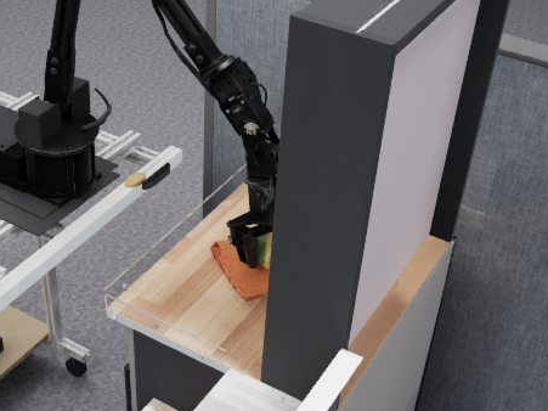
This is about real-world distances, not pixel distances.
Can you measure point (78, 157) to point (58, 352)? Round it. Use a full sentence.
The distance from point (78, 157) to point (58, 352) is 0.75 meters.
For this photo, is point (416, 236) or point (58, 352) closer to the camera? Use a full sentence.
Between point (416, 236) and point (58, 352), the one that comes first in depth is point (416, 236).
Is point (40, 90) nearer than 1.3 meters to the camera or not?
no
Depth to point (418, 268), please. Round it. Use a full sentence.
Point (418, 268) sits 1.07 meters from the camera.
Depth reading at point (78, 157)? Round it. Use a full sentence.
The distance from the camera to point (78, 157) is 1.09 meters.
